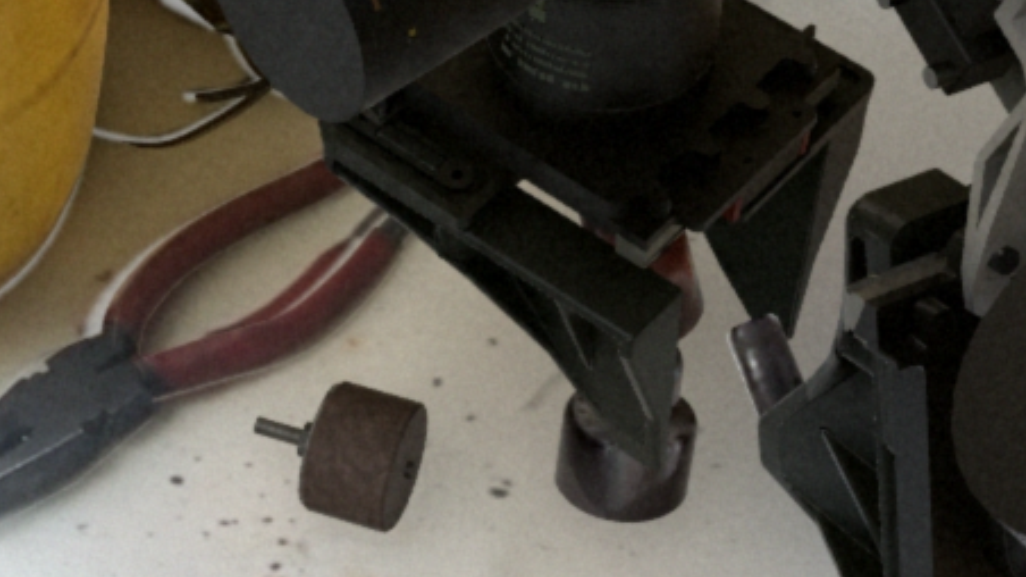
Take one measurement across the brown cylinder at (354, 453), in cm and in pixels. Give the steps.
Actual size: about 4.7 cm
Endpoints: (254, 423), (417, 472)
Size in pixels = sqrt((417 - 254)^2 + (472 - 423)^2) = 170 px
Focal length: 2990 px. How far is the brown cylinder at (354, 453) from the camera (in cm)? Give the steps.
Distance = focal length * actual size / size in pixels = 2990 * 4.7 / 170 = 82.7 cm
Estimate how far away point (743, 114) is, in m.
0.73
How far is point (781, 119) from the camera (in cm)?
73.6
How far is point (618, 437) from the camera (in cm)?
78.4
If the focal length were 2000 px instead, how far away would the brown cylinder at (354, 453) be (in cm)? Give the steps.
Distance = focal length * actual size / size in pixels = 2000 * 4.7 / 170 = 55.3 cm
